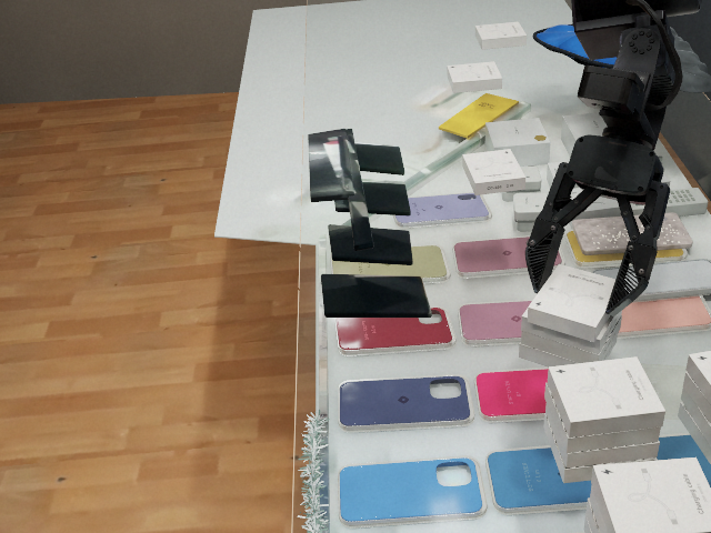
deeper of point 181,356 and the white cable box seen at 559,303 - Point 181,356
point 263,237 ↔ the white cable box seen at 559,303 distance - 2 feet
point 607,414 compared to point 229,263, nearer - Point 607,414
dist point 229,263 to point 564,348 - 7 feet
distance between point 181,356 and point 607,414 - 6 feet
point 63,488 distance from viewpoint - 7 feet
Euclidean point 63,488–point 131,324 - 2 feet
point 564,348 z-depth - 3 feet
